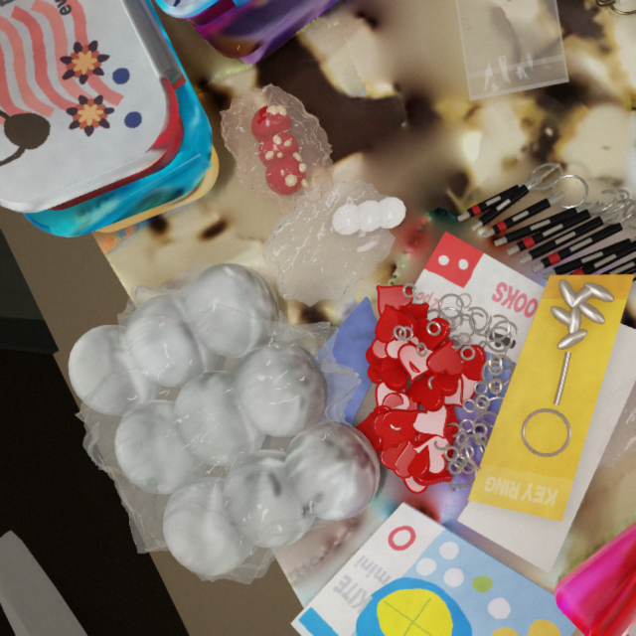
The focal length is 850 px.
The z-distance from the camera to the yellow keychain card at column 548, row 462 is 0.553 meters.
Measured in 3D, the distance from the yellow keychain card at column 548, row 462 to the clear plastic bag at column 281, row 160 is 0.268 meters.
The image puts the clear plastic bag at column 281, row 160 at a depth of 0.581 meters.
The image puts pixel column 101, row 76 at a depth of 0.518 meters.
